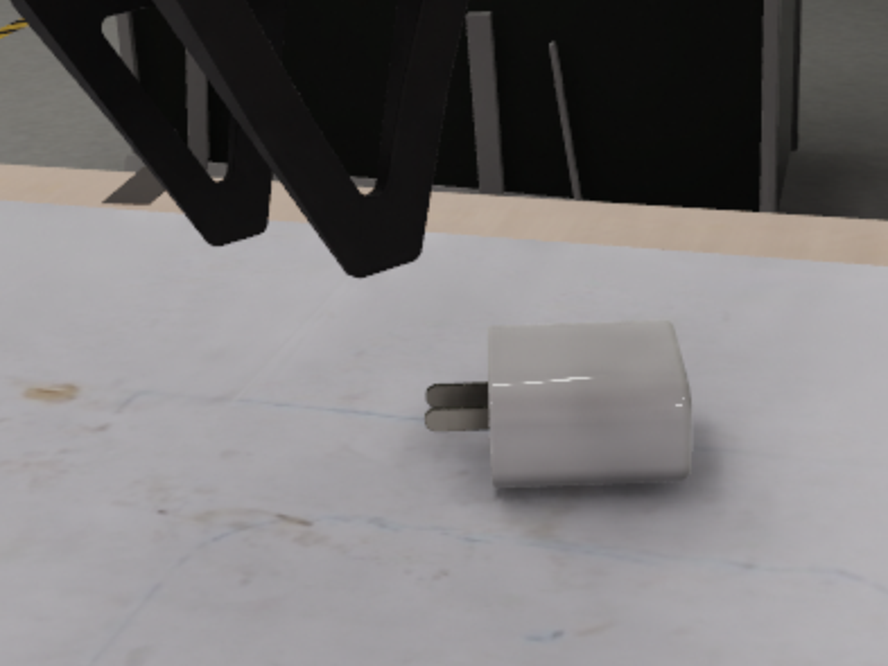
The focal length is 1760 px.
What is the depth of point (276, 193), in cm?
68.9
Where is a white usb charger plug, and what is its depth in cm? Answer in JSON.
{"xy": [552, 421], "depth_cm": 41.9}
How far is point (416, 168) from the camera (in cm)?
32.9
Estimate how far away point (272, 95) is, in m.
0.312
